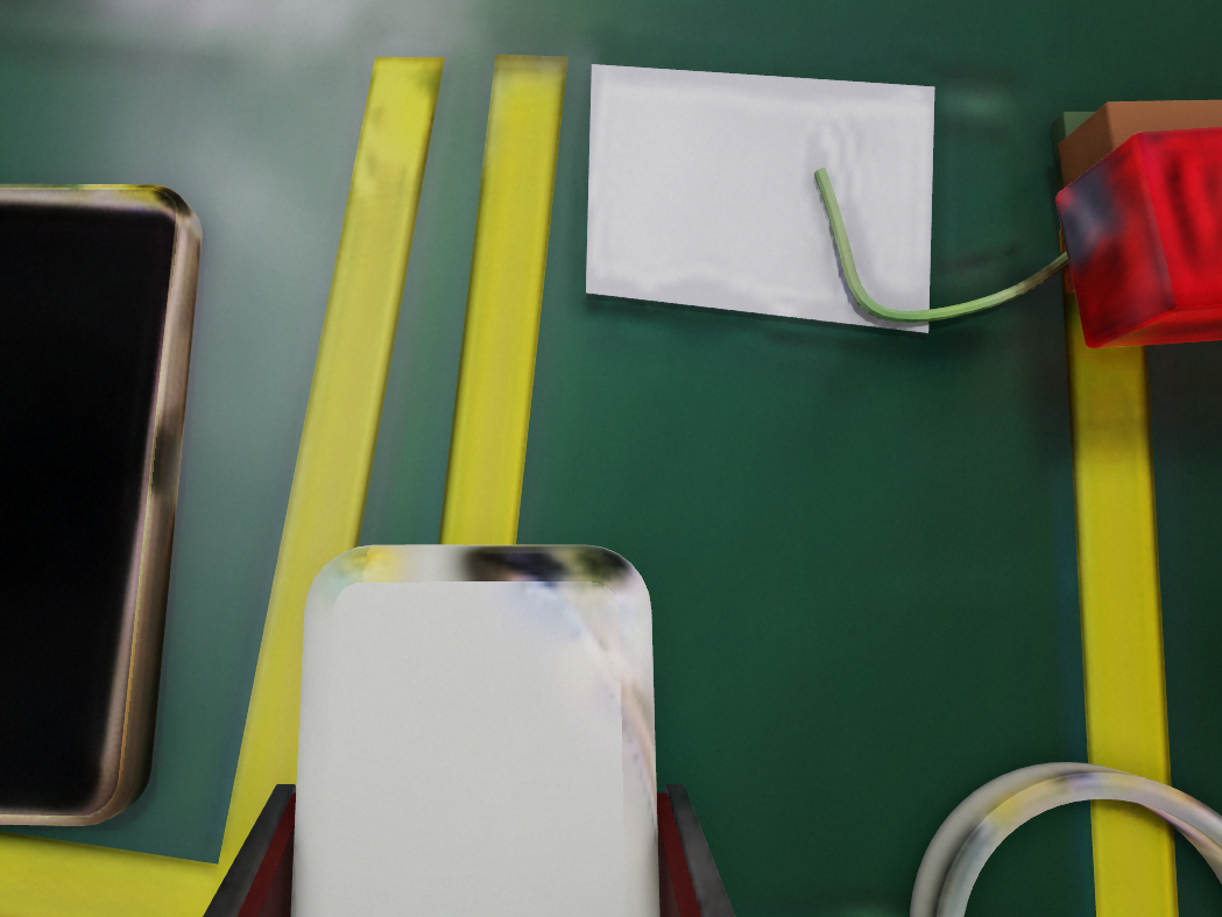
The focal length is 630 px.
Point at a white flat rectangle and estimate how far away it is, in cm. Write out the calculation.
Pixel: (720, 146)
Opposite edges: (588, 187), (931, 209)
Apparent size = √((931 − 588)² + (209 − 187)²) = 344 px
Real size ≈ 10.3 cm
Depth = focal length × real size / apparent size = 630 × 10.3 / 344 = 18.9 cm
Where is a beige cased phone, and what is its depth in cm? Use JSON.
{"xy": [49, 584], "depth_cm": 16.6}
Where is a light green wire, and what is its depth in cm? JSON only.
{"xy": [882, 311], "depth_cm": 17.9}
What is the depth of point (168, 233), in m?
0.18
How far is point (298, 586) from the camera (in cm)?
17.6
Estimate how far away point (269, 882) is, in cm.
9.8
